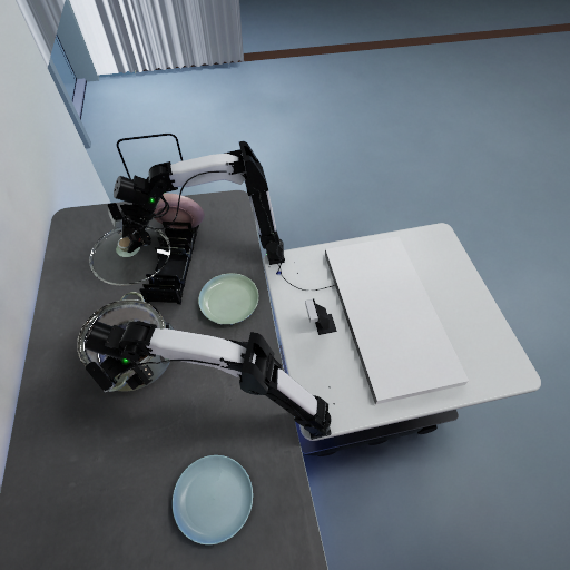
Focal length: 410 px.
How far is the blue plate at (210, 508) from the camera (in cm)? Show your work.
Physical size ≈ 19.8 cm
Edges: (172, 499), (252, 499)
Apparent size = 252 − 172 = 80 px
Depth = focal length × physical size / apparent size = 410 × 19.8 / 80 = 101.5 cm
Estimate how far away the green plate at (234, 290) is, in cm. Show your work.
Physical size ≈ 19.5 cm
Edges: (208, 318), (248, 278)
Apparent size = √((248 − 208)² + (318 − 278)²) = 57 px
Depth = focal length × physical size / apparent size = 410 × 19.5 / 57 = 140.3 cm
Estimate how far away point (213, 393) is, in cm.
119.2
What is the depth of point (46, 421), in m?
1.145
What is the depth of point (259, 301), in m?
1.373
